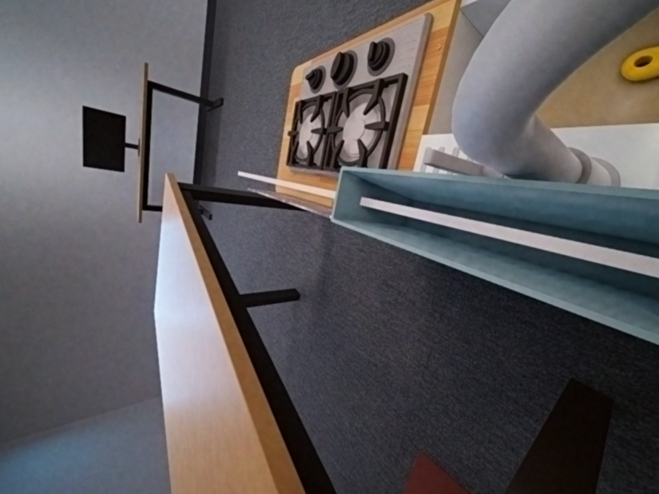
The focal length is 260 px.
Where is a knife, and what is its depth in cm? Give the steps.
Pixel: (652, 55)
Edge pixels: (651, 47), (658, 75)
Size in the image = √((658 − 651)² + (75 − 47)²) = 29 px
True size ≈ 2.8 cm
Distance = focal length × true size ÷ size in the image = 260 × 2.8 ÷ 29 = 25.1 cm
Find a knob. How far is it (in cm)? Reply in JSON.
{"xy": [377, 59], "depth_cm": 35.5}
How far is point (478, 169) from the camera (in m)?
0.215
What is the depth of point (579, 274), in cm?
17.3
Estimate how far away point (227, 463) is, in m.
0.319
